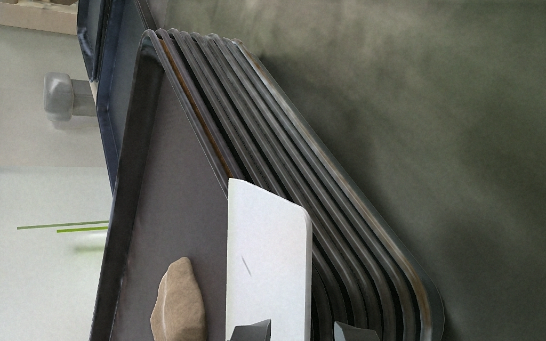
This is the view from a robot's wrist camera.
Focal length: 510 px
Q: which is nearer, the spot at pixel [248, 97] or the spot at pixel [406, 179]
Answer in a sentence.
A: Of the spot at pixel [248, 97] and the spot at pixel [406, 179], the camera is closer to the spot at pixel [406, 179].
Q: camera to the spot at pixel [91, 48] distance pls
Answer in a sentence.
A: Relative to the camera, the spot at pixel [91, 48] sits at a depth of 148.9 centimetres.
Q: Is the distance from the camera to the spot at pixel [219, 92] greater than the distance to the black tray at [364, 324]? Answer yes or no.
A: yes
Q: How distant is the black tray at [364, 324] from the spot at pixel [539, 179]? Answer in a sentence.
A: The segment joining the spot at pixel [539, 179] and the black tray at [364, 324] has a length of 11.7 centimetres.
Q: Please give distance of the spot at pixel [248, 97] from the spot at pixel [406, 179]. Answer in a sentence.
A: The actual distance between the spot at pixel [248, 97] and the spot at pixel [406, 179] is close to 15.6 centimetres.
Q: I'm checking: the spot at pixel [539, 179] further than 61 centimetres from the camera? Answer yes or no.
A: no
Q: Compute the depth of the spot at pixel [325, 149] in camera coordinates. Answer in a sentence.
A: The camera is separated from the spot at pixel [325, 149] by 41.9 centimetres.
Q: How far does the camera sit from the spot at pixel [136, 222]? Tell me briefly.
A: The spot at pixel [136, 222] sits 64.6 centimetres from the camera.
